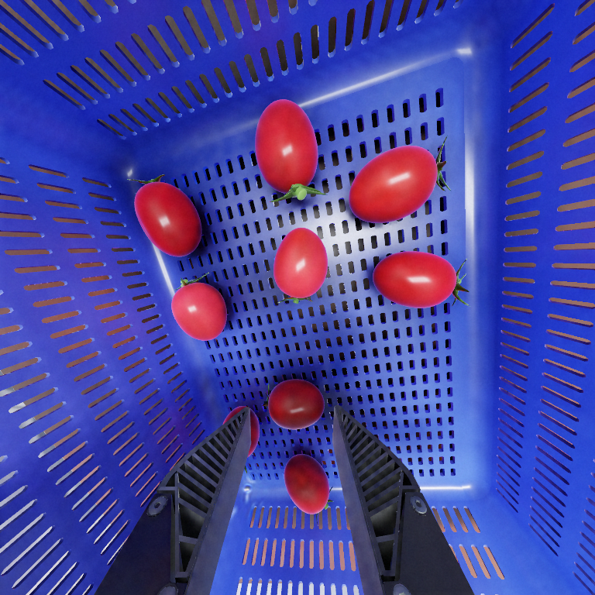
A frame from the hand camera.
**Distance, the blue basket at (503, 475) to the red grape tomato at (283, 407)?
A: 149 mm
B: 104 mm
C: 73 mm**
A

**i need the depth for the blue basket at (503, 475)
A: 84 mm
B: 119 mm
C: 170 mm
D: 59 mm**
B

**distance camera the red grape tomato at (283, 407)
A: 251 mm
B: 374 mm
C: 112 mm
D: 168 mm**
C

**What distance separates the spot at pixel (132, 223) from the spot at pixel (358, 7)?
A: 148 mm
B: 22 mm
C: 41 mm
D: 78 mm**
A

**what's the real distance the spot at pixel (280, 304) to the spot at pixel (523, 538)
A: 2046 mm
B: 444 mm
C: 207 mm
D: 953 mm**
C

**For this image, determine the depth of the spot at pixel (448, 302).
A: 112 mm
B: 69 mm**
A

